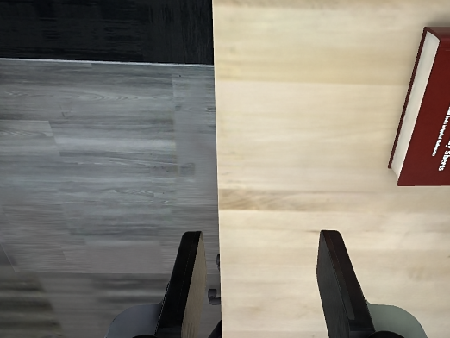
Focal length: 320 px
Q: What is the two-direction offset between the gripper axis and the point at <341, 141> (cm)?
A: 11.3 cm to the right and 9.5 cm down
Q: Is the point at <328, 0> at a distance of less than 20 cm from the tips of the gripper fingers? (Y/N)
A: N
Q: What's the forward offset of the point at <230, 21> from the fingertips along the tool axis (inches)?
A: about 11.1 in
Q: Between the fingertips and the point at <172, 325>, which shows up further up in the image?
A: the fingertips
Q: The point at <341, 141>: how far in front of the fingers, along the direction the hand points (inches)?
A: about 12.1 in
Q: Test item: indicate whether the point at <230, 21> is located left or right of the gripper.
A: left
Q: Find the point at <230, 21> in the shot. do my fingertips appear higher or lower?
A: lower
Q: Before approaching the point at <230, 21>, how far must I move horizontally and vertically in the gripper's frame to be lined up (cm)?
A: 3.0 cm to the left and 6.0 cm up
